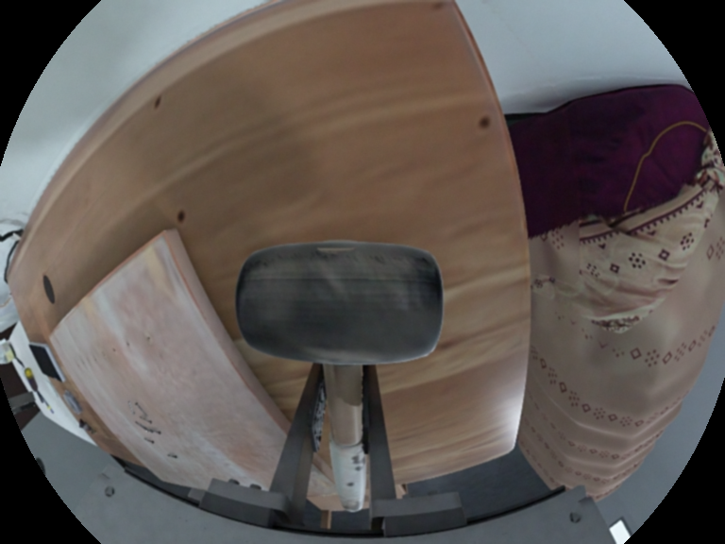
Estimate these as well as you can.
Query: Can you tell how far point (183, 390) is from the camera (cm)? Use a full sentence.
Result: Point (183, 390) sits 18.2 centimeters from the camera.
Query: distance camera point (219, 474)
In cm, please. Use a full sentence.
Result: Along the camera's viewing axis, point (219, 474) is 23.1 centimeters out.
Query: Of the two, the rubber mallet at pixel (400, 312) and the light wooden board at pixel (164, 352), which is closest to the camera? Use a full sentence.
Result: The nearer to the camera, of the rubber mallet at pixel (400, 312) and the light wooden board at pixel (164, 352), is the rubber mallet.
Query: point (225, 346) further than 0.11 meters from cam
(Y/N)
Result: Y.
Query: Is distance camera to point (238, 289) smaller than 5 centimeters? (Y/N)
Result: N.
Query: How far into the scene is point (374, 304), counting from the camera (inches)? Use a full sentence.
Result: The distance from the camera to point (374, 304) is 3.5 inches.
